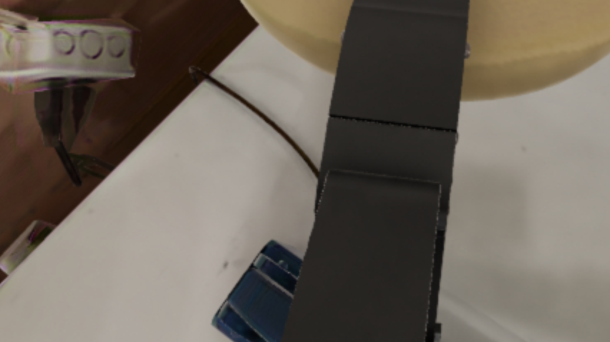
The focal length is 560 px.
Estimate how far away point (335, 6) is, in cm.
15.6
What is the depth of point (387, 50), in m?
0.12
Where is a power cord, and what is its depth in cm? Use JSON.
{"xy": [302, 153], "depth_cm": 43.6}
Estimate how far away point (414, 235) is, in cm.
10.2
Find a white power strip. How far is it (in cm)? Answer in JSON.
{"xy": [92, 50], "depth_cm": 50.6}
